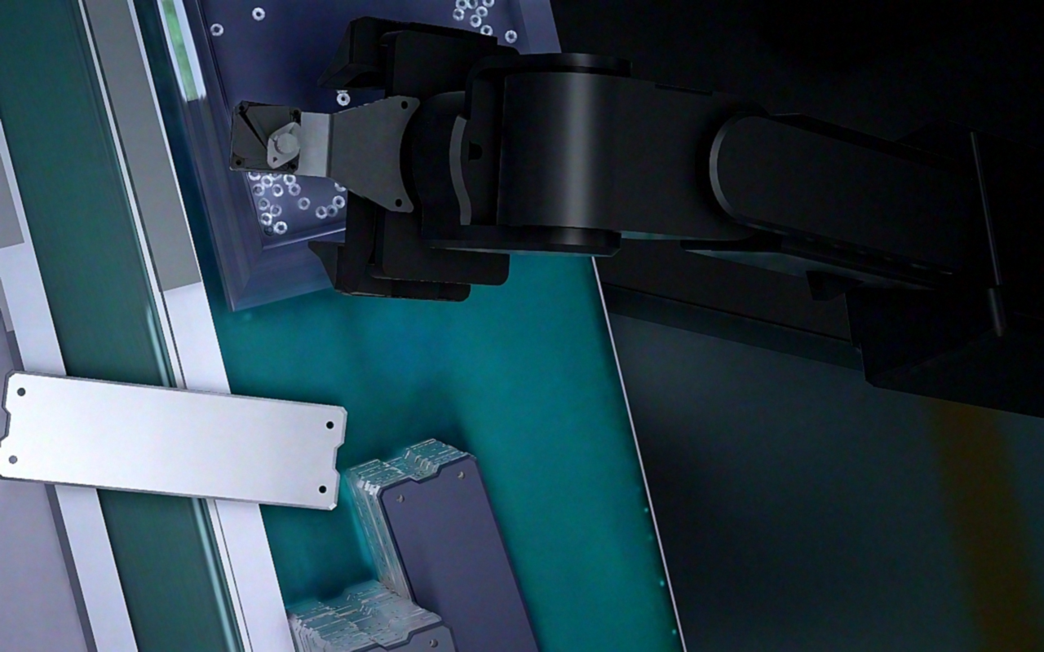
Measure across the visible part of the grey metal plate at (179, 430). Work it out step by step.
True span ~ 16.0 cm
Opposite edges: (5, 424), (335, 461)
Span in the image = sqrt((335 - 5)**2 + (461 - 424)**2) = 332 px
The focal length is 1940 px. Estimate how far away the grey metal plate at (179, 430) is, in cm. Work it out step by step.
Depth = focal length * true span / span in the image = 1940 * 16.0 / 332 = 93.5 cm
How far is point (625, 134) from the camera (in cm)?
72.6
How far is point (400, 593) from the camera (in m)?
0.945
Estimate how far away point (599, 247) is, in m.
0.733
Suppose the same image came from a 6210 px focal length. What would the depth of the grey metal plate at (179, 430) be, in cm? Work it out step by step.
Depth = focal length * true span / span in the image = 6210 * 16.0 / 332 = 299.3 cm
